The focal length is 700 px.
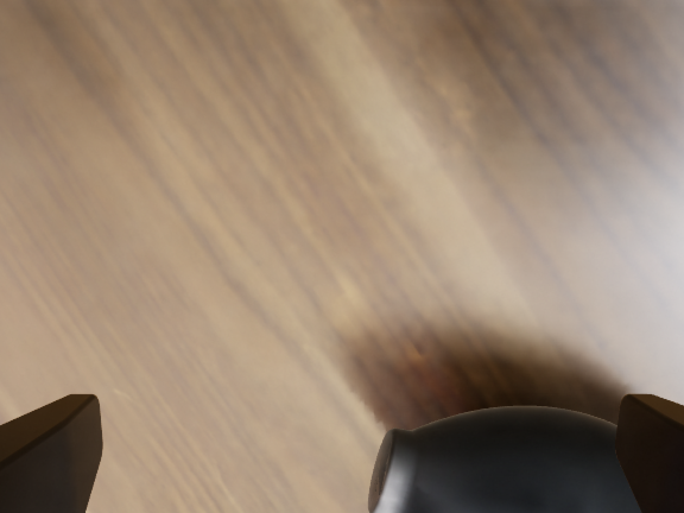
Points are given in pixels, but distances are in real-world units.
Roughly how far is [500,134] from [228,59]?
0.074 m

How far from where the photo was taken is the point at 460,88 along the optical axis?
17.4 centimetres

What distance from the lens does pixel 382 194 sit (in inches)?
7.39

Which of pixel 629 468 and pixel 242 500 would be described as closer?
pixel 629 468

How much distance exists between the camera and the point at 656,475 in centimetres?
10.0

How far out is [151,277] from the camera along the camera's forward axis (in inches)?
8.45

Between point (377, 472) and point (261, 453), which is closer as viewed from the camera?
point (377, 472)

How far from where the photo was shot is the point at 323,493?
0.222 meters

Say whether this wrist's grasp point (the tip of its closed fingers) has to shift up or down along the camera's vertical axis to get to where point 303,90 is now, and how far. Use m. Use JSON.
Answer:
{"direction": "up", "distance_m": 0.070}

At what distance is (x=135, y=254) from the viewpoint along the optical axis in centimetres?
21.3

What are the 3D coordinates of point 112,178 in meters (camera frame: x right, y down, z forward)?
(-0.069, -0.023, 0.207)

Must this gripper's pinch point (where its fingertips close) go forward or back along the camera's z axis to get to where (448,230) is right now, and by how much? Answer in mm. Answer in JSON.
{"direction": "forward", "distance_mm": 76}

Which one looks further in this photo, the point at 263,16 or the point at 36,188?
the point at 36,188

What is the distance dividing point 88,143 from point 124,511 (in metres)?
0.132

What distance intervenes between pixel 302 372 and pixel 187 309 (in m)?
0.040

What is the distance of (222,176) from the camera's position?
0.649ft

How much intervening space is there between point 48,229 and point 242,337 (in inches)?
2.82

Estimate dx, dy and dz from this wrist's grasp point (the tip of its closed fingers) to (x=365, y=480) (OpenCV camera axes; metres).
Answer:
(0.004, 0.042, 0.106)

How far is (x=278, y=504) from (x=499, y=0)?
0.164 m

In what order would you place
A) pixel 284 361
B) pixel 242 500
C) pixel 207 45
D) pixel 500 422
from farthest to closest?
pixel 242 500 → pixel 284 361 → pixel 207 45 → pixel 500 422

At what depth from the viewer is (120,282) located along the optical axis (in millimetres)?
218

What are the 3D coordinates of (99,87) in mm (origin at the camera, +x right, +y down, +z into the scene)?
(-70, -49, 199)

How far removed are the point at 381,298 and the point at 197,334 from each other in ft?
0.198

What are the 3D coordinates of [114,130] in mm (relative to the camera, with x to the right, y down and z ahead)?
(-66, -37, 202)

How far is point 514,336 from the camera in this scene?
190mm

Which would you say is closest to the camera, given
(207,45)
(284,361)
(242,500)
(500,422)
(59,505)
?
(59,505)

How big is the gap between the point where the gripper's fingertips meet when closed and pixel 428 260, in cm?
8.6
